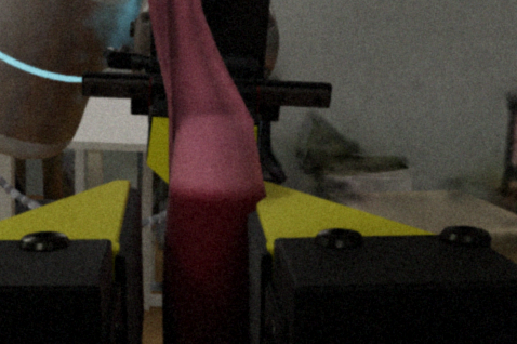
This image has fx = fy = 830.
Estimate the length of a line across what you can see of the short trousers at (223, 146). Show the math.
Real size ≈ 1.2 cm
Edge pixels: (168, 150), (257, 145)
Size in pixels = √((257 − 168)² + (150 − 145)²) = 89 px
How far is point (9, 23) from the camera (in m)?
0.60
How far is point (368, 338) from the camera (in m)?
0.07
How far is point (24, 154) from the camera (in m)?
0.64
